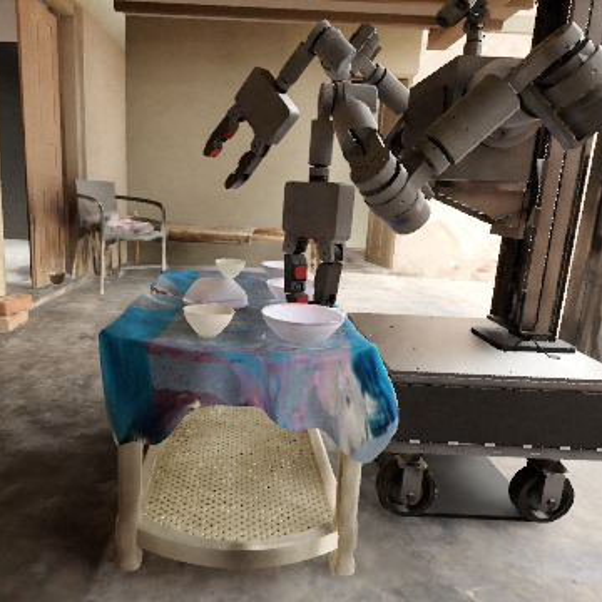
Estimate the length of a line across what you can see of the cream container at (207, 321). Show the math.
Actual size ≈ 7.7 cm
Opposite edges: (187, 321), (229, 321)
Size in the image = 229 − 187 = 42 px
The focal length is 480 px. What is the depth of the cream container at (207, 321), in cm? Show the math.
Distance = focal length × actual size / size in the image = 480 × 7.7 / 42 = 88.0 cm
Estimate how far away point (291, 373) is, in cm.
80.6
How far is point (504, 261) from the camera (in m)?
1.265
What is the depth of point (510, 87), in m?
0.725
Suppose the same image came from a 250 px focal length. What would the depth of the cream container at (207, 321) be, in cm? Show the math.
Distance = focal length × actual size / size in the image = 250 × 7.7 / 42 = 45.8 cm
